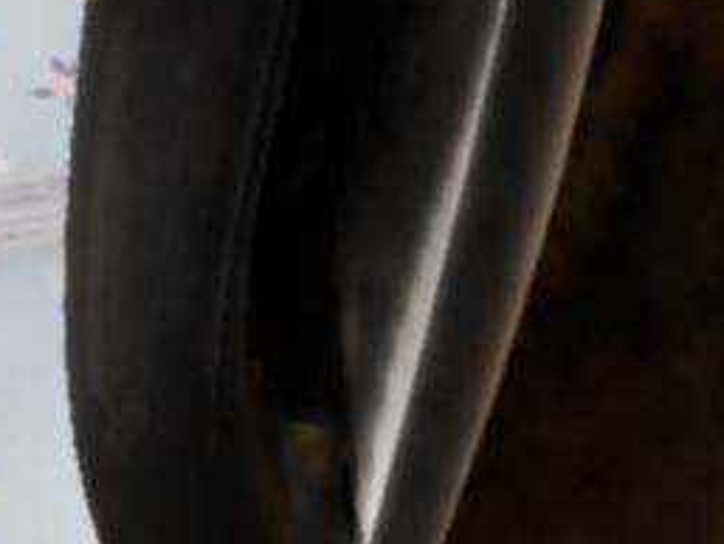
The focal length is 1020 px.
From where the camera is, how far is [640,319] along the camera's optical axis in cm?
14.4

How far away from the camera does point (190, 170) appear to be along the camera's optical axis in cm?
11.2

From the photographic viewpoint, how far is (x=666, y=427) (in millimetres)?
137

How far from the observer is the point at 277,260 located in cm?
19.2

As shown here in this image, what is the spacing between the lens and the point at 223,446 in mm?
146

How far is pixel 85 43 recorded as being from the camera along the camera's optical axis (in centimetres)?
10.4

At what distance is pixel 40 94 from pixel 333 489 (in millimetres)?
532

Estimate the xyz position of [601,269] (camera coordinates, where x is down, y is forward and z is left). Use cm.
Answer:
(0.0, 15.5, -3.5)

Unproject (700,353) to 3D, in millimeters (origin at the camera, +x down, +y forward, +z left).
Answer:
(10, 132, -42)

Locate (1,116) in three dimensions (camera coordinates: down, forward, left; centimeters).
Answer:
(-11.9, 76.7, 27.7)

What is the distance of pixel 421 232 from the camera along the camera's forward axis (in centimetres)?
12.5

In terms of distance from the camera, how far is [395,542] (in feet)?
0.254

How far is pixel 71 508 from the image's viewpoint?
26.86 inches
